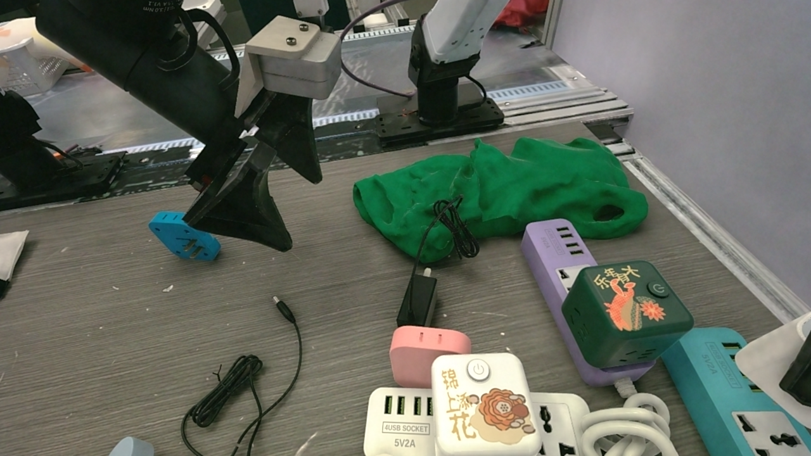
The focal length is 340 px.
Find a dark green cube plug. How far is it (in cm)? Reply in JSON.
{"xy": [603, 332], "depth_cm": 22.9}
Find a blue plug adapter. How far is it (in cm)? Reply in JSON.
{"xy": [188, 243], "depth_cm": 37.2}
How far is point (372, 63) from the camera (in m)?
0.751
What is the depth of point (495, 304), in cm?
33.7
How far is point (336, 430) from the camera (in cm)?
27.3
